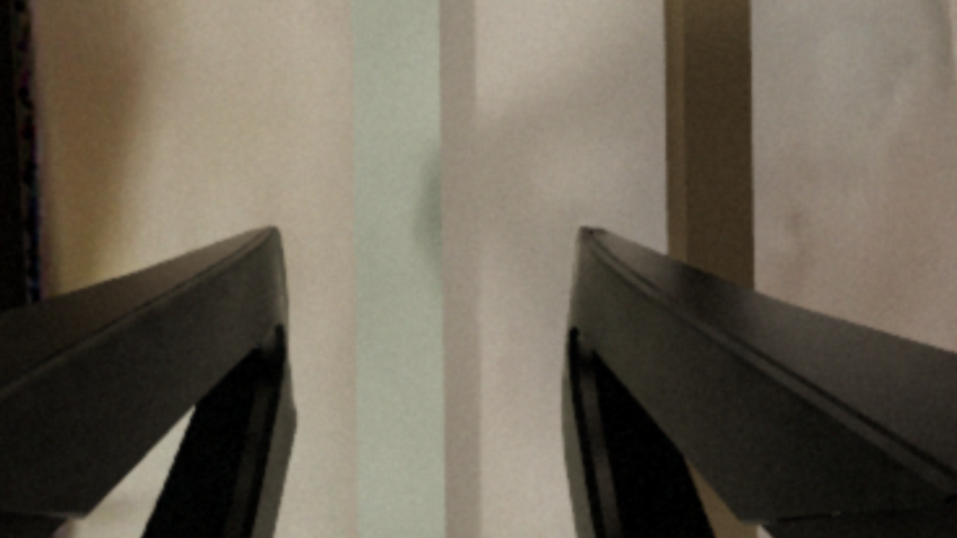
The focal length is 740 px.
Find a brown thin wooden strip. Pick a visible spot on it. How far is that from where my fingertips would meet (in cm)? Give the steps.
Where the fingertips would meet: at (422, 280), depth ≈ 8.6 cm
Brown thin wooden strip: at (719, 180), depth ≈ 12.0 cm
Forward = object depth - fingertip depth = 12.0 - 8.6 = 3.4 cm
Right of the fingertips ≈ 4.8 cm
Down from the fingertips ≈ -1.1 cm
Distance = √(forward² + right² + down²) = √(3.4² + 4.8² + (-1.1)²) = 6.0 cm
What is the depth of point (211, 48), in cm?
12.9
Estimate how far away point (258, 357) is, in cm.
7.8
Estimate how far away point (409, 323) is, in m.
0.12
